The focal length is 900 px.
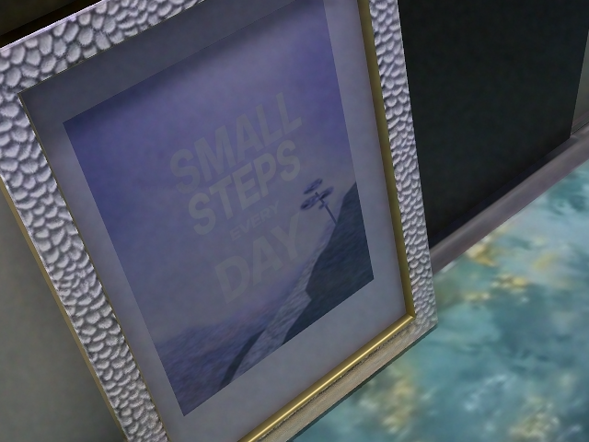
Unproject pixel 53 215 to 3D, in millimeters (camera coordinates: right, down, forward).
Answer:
(-114, -3, 428)

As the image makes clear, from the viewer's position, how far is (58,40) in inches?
15.53

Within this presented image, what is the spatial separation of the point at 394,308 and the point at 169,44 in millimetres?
286

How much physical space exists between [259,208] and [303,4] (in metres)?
0.12

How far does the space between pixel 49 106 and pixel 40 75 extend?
0.070 feet

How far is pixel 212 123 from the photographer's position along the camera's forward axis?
1.562 feet

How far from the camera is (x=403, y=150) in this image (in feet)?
1.87

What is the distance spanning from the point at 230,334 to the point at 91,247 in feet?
0.41

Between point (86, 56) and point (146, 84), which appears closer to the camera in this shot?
point (86, 56)

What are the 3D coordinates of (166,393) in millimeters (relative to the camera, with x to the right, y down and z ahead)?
(-76, 102, 535)

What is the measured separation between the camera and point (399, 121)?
0.56 meters

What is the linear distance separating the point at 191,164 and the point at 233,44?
67 mm

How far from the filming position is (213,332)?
539mm

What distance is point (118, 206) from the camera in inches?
18.10

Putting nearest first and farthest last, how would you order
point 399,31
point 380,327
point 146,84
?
point 146,84 → point 399,31 → point 380,327

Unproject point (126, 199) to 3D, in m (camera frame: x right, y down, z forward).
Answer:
(-0.086, -0.011, 0.461)

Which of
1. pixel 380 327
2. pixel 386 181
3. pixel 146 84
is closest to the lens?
pixel 146 84

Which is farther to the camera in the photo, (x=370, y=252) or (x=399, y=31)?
(x=370, y=252)

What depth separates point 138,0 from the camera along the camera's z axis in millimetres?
411

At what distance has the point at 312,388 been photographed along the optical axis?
61.8cm

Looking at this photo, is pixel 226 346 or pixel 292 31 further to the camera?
pixel 226 346

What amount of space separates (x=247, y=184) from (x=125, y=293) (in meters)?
0.09

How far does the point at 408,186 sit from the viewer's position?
0.59m
